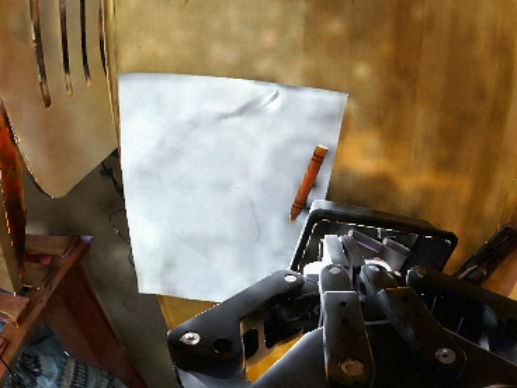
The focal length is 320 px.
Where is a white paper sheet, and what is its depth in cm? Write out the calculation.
Location: (180, 179)
Endpoints: (123, 180), (324, 199)
Span in the image = sqrt((324 - 123)^2 + (199 - 180)^2) = 202 px
Real span: about 21.5 cm
Depth = focal length * real span / span in the image = 320 * 21.5 / 202 = 34.1 cm
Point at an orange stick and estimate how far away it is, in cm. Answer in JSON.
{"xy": [309, 180], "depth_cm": 31.0}
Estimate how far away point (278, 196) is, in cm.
32.4
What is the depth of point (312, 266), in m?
0.138
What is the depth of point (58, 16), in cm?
25.4
